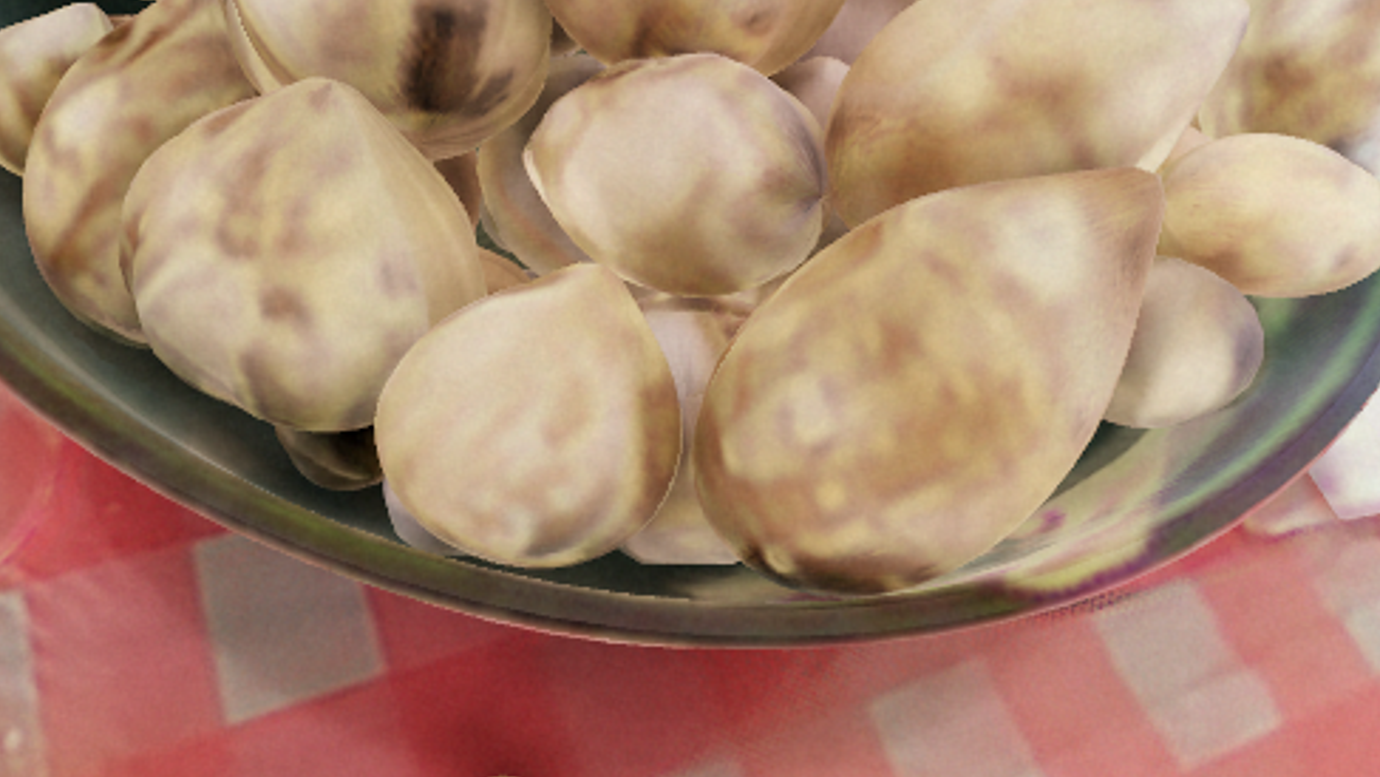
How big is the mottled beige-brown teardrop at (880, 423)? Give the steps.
Physical size ≈ 5.8 cm
Endpoints: (742, 562), (1137, 167)
Size in the image = √((1137 − 742)² + (562 − 167)²) = 559 px
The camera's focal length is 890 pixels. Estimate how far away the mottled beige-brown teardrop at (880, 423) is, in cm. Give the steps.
Distance from the camera = focal length × physical size ÷ size in the image = 890 × 5.8 ÷ 559 = 9.2 cm
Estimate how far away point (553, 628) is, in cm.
9.3
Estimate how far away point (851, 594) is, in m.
0.10
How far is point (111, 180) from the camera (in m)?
0.12
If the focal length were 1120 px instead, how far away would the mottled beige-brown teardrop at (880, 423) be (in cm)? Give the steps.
Distance from the camera = focal length × physical size ÷ size in the image = 1120 × 5.8 ÷ 559 = 11.6 cm
